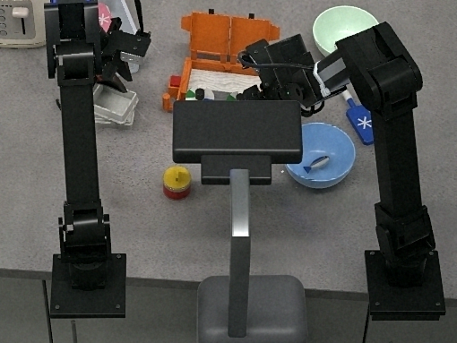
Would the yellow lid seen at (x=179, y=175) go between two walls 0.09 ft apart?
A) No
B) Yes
A) No
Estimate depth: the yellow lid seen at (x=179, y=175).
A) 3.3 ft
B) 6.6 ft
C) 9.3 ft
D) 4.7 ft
C) 9.3 ft
